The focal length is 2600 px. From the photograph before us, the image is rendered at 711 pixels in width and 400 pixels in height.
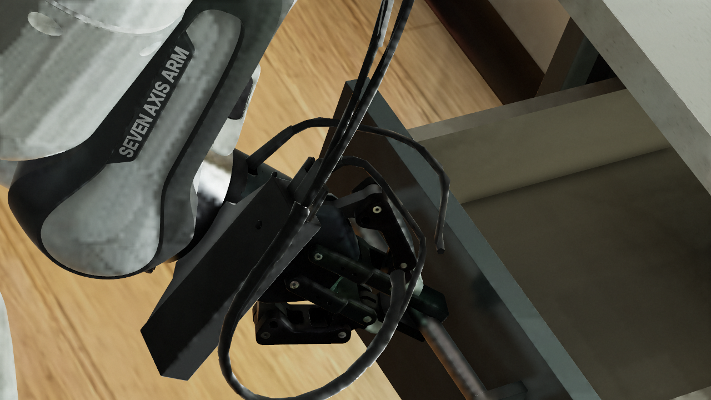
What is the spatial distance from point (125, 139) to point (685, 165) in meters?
0.684

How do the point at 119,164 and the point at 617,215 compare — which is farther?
the point at 617,215

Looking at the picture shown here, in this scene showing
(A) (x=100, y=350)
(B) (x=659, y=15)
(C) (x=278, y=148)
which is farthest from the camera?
(A) (x=100, y=350)

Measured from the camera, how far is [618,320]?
176.8 cm

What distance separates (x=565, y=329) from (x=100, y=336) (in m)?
0.969

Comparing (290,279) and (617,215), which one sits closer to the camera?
(290,279)

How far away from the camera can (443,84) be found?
3.018 m

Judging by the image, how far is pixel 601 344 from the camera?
5.740 feet

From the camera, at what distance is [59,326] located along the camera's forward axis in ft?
8.618

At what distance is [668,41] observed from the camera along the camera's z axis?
68.34 inches

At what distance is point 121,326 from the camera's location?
2647 mm

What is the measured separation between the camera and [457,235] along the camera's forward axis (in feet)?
5.307

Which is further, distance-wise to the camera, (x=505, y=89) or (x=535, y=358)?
(x=505, y=89)

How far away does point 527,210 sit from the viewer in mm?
1818

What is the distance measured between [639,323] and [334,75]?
124.8 centimetres

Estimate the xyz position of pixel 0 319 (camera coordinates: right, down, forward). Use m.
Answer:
(-0.153, 0.052, 1.120)

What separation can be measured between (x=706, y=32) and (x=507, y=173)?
17.1 cm

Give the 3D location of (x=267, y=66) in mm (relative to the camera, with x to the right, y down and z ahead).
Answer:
(-100, -152, 2962)

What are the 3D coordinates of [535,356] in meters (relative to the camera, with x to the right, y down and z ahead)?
(0.109, 0.095, 1.572)

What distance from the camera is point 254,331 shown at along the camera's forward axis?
2.688m

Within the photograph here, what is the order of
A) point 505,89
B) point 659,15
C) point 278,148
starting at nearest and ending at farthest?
point 278,148 < point 659,15 < point 505,89

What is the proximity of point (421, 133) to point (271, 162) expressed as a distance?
114.6cm

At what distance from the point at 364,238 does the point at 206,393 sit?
100.0cm
